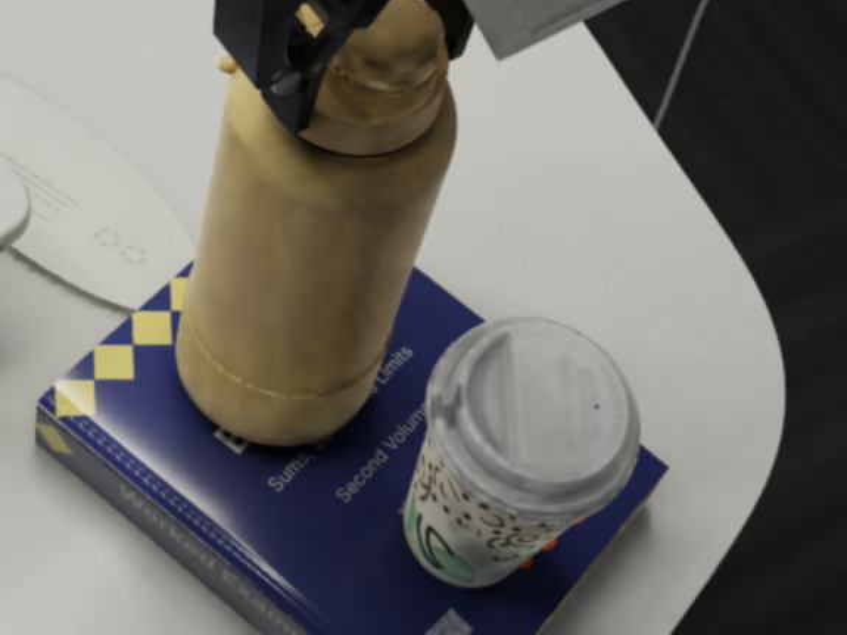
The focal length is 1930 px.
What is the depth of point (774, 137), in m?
2.09
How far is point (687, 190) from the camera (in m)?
1.08
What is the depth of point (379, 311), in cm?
80.1
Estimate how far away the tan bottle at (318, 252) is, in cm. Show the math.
True span ≈ 8.8 cm
Endpoints: (200, 228), (410, 272)
Span in the image = √((410 − 200)² + (272 − 228)²) = 215 px
Depth = focal length × true span ÷ span in the image = 1930 × 8.8 ÷ 215 = 79.0 cm
